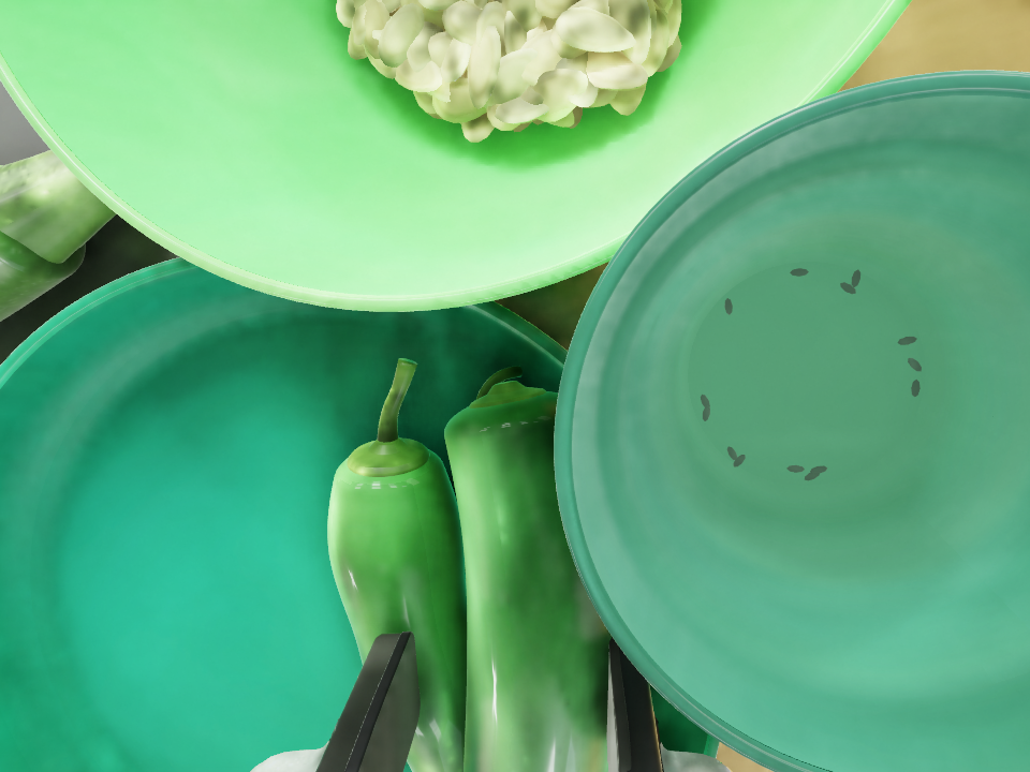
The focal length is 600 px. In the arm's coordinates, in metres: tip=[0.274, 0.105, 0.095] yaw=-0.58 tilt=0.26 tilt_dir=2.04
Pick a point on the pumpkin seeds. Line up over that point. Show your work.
Pumpkin seeds: pixel (495, 89)
Where the gripper would land: (538, 619)
Gap right in the picture ≈ -0.009 m
Gap up in the picture ≈ 0.123 m
Picture right, in the arm's axes = (cos(yaw), sin(yaw)) = (cos(-0.58), sin(-0.58)) = (0.836, -0.548)
Picture up, in the arm's axes = (-sin(yaw), cos(yaw)) = (0.548, 0.836)
Move = gap right · picture right + gap up · picture up = -0.009 · (0.836, -0.548) + 0.123 · (0.548, 0.836) = (0.060, 0.108) m
Goal = tip + move = (0.274, 0.105) + (0.060, 0.108) = (0.334, 0.213) m
Distance to move = √(0.060² + 0.108²) = 0.124 m
Lined up before the move (within 0.02 m)? 0.124 ≥ 0.02, so no
